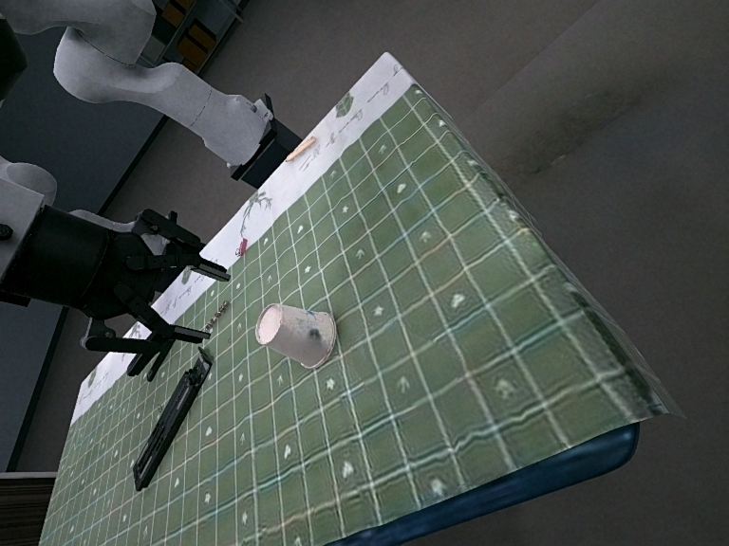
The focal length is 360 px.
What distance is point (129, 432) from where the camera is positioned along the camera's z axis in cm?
81.2

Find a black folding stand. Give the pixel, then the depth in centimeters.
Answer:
(183, 401), 66.3 centimeters

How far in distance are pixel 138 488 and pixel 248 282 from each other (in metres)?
0.42

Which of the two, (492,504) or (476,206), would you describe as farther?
(476,206)

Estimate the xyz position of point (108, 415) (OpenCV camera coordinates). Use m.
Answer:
(-0.667, 0.372, 0.939)

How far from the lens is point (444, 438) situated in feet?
1.12

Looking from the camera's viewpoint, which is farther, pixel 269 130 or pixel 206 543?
pixel 269 130

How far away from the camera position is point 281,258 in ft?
2.12

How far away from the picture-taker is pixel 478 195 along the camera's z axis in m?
0.41

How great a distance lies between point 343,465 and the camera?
401mm

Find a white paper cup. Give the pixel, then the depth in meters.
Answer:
(278, 326), 0.438 meters

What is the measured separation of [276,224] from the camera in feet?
2.31

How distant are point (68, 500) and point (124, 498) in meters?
0.36

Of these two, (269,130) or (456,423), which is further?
(269,130)

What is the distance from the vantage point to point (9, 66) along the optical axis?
269 millimetres

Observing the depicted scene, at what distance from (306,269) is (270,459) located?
277 millimetres

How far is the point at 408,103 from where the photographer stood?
0.56 m

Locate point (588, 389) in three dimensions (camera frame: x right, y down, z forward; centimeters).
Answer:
(17.2, 8.9, 27.6)

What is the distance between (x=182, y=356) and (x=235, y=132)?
526 mm
